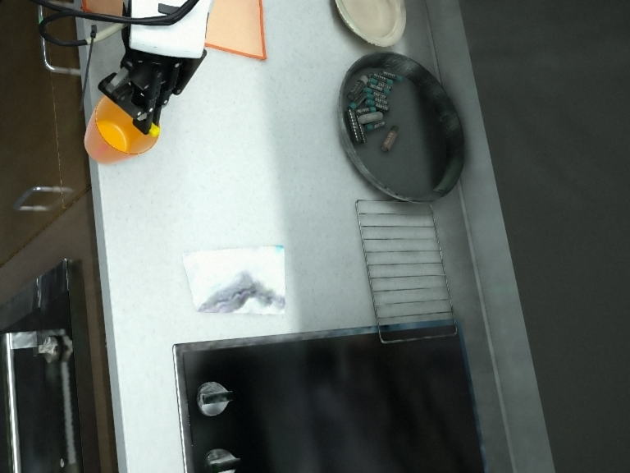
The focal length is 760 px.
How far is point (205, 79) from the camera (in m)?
1.045
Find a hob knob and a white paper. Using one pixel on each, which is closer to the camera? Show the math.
Hob knob: at (210, 398), depth ≈ 89.4 cm
White paper: at (241, 287), depth ≈ 99.1 cm
Compare the depths: 89.4 < 99.1
Closer: hob knob
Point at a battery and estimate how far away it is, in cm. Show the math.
Pixel: (354, 135)
Edge pixels: (348, 110), (357, 141)
Apparent span = √((357 - 348)² + (141 - 110)²) = 32 px
True span ≈ 5.1 cm
Distance = focal length × true span / apparent span = 760 × 5.1 / 32 = 121.1 cm
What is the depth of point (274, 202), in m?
1.060
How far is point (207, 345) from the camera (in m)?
0.941
